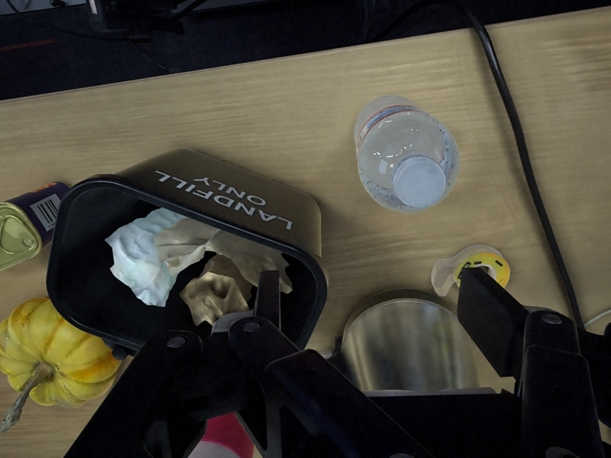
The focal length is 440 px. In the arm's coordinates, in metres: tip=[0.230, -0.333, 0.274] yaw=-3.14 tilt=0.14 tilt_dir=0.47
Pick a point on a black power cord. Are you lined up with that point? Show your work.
Black power cord: at (556, 249)
Going straight down, the gripper lands at: (352, 145)
Gap right in the picture ≈ 0.203 m
Gap up in the picture ≈ -0.095 m
Picture right, in the arm's axes = (cos(yaw), sin(yaw)) = (cos(-3.14), sin(-3.14)) = (-1.000, -0.002)
Picture up, in the arm's axes = (-sin(yaw), cos(yaw)) = (0.002, -1.000)
Move = gap right · picture right + gap up · picture up = 0.203 · (-1.000, -0.002) + (-0.095) · (0.002, -1.000) = (-0.203, 0.095) m
New position = tip + move = (0.230, -0.333) + (-0.203, 0.095) = (0.027, -0.238) m
Length of the move = √((-0.203)² + 0.095²) = 0.224 m
Lined up (within 0.02 m)? 0.224 ≥ 0.02, so no
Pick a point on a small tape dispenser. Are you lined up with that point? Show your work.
Small tape dispenser: at (477, 254)
Going straight down, the gripper lands at: (352, 145)
Gap right in the picture ≈ 0.127 m
Gap up in the picture ≈ -0.102 m
Picture right, in the arm's axes = (cos(yaw), sin(yaw)) = (cos(-3.14), sin(-3.14)) = (-1.000, -0.002)
Picture up, in the arm's axes = (-sin(yaw), cos(yaw)) = (0.002, -1.000)
Move = gap right · picture right + gap up · picture up = 0.127 · (-1.000, -0.002) + (-0.102) · (0.002, -1.000) = (-0.127, 0.102) m
New position = tip + move = (0.230, -0.333) + (-0.127, 0.102) = (0.103, -0.231) m
Length of the move = √((-0.127)² + 0.102²) = 0.163 m
Lined up (within 0.02 m)? 0.163 ≥ 0.02, so no
